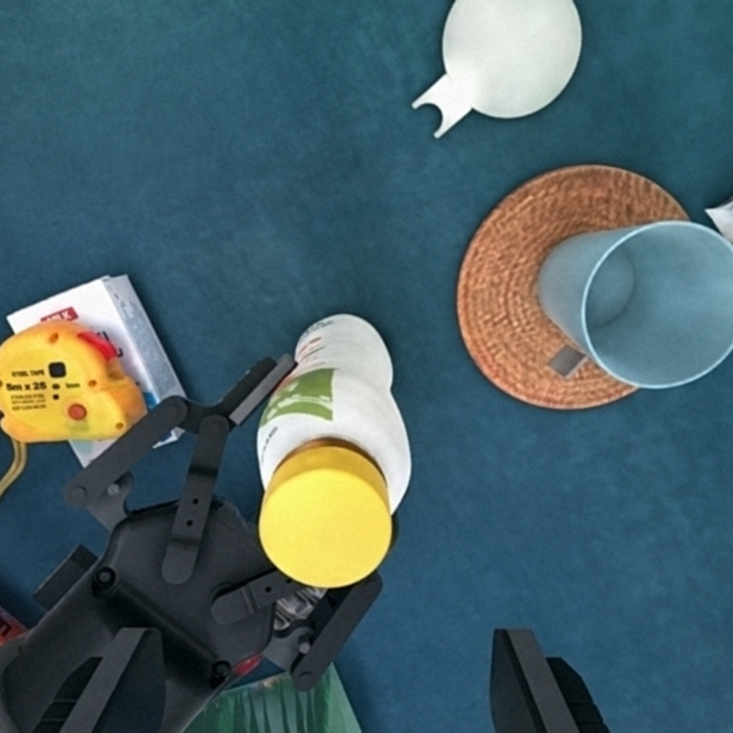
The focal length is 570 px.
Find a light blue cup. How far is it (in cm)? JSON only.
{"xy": [658, 290], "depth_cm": 33.5}
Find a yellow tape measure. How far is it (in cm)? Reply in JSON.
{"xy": [61, 394], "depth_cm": 31.2}
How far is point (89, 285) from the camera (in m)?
0.335
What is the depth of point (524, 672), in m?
0.102
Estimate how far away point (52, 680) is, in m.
0.209
